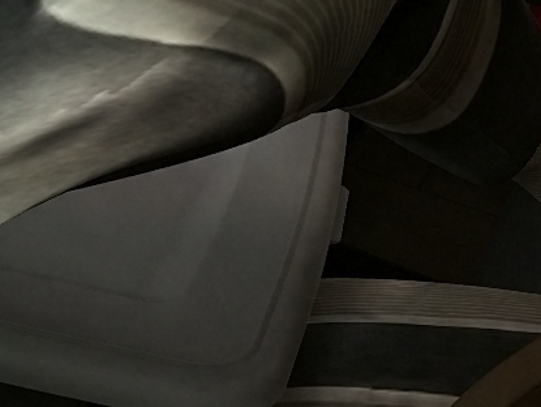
Operator: what is distance between pixel (x=468, y=347) and pixel (x=142, y=301)
(Unit: m)
Robot: Roughly 0.15 meters.
Operator: Quick one: depth of pixel (x=163, y=55)? (Unit: m)
Robot: Roughly 0.25 meters.
Operator: Would you say pixel (x=146, y=356) sits under 1 meter away from the camera? True or false?
Robot: True.
Operator: Please report the distance between the lens and pixel (x=142, y=301). (Unit: m)
Robot: Roughly 0.59 meters.
